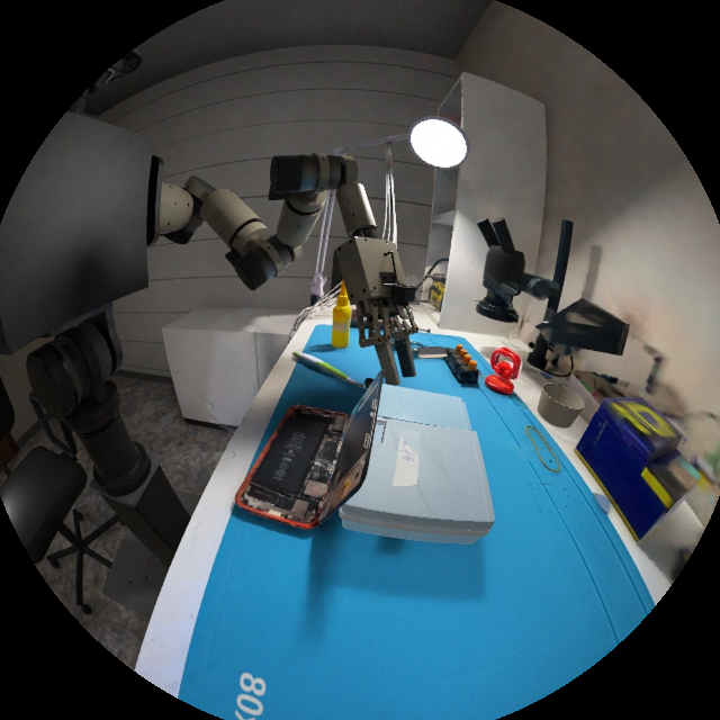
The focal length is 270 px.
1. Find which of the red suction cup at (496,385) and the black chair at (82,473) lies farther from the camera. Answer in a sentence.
The black chair is farther.
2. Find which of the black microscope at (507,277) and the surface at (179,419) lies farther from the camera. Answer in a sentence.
The surface at (179,419) is farther.
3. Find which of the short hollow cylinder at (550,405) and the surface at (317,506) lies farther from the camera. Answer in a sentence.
The short hollow cylinder at (550,405) is farther.
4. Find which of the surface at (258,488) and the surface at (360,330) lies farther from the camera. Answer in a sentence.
The surface at (360,330) is farther.
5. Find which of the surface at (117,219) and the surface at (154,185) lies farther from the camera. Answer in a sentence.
The surface at (154,185) is farther.
